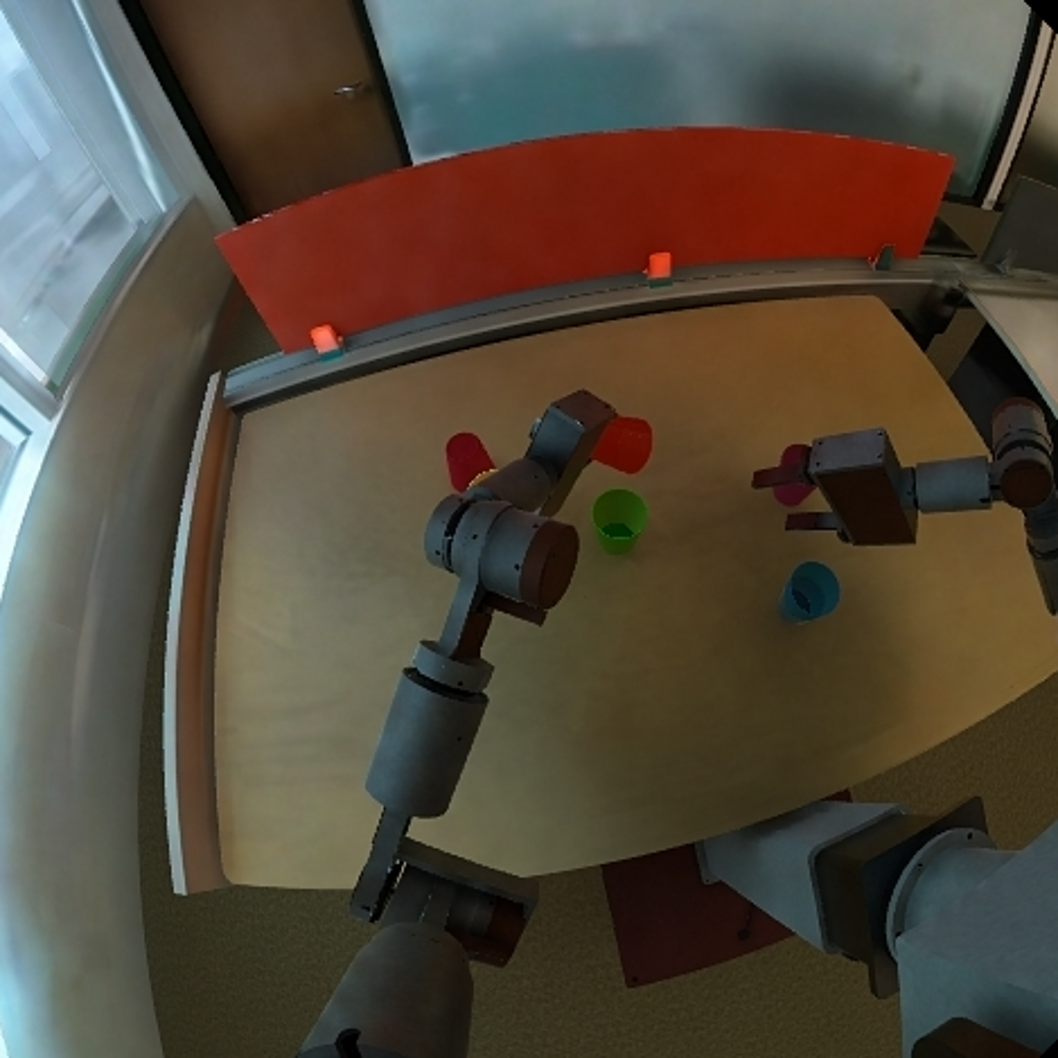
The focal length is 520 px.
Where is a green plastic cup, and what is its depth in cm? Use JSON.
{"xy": [612, 531], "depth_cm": 75.8}
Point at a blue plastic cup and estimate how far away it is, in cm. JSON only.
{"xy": [817, 585], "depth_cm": 62.7}
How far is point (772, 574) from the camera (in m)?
0.689
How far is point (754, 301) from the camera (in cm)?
95.8
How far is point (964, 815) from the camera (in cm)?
28.2
